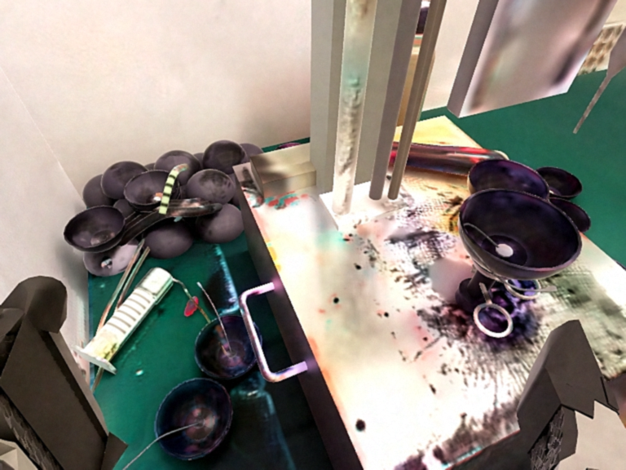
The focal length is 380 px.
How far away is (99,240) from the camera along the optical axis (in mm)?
529

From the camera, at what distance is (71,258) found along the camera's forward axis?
565mm

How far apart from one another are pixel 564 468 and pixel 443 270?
28.9 centimetres

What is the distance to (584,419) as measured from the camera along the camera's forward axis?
0.08 metres

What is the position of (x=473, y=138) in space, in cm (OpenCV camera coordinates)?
(32.8, -19.8, 77.0)

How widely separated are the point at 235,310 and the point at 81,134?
1.316ft

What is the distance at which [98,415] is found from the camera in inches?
4.13

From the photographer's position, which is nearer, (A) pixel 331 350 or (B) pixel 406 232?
(A) pixel 331 350

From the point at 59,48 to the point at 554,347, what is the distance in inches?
26.12

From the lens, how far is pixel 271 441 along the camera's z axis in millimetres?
400

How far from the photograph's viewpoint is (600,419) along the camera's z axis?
0.08m

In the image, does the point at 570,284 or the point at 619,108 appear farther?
the point at 619,108

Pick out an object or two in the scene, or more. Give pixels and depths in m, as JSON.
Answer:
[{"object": "black hollow half ball", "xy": [108, 232], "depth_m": 0.541}, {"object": "white striped cylinder", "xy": [135, 312], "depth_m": 0.467}, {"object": "dark hollow hemisphere", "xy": [242, 348], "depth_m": 0.463}]

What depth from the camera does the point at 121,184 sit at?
582mm

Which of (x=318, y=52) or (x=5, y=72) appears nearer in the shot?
(x=318, y=52)

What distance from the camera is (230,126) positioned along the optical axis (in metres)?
0.71

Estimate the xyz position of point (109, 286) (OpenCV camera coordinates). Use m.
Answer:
(-0.283, 0.072, 0.525)

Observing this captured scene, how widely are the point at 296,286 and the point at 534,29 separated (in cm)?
24.5
